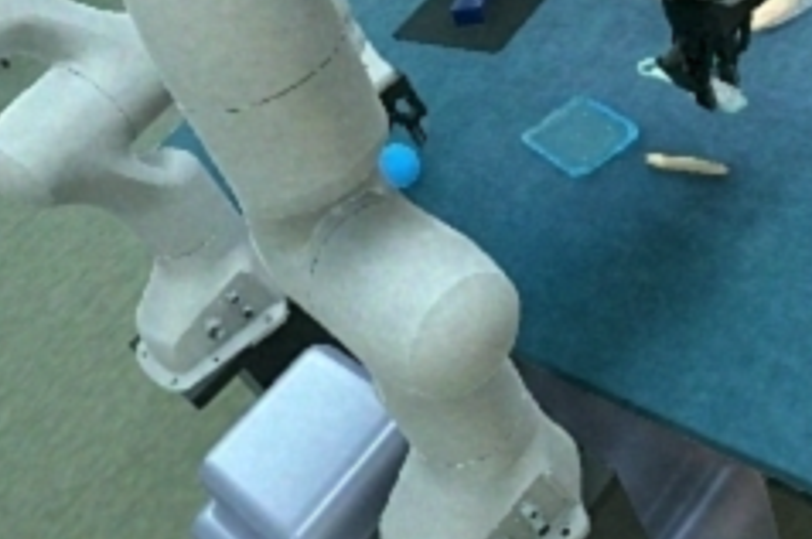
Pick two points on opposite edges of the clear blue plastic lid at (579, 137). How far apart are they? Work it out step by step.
Real size ≈ 11.5 cm
Edge pixels: (548, 160), (614, 113)
Size in pixels = √((614 − 548)² + (160 − 113)²) = 81 px
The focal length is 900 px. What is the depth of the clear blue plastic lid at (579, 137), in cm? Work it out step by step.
Depth = focal length × real size ÷ size in pixels = 900 × 11.5 ÷ 81 = 127.8 cm
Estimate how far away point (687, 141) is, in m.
1.173
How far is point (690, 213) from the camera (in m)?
1.083
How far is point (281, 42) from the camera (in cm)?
49.0
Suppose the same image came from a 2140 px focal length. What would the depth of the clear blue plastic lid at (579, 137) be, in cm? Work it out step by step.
Depth = focal length × real size ÷ size in pixels = 2140 × 11.5 ÷ 81 = 303.8 cm
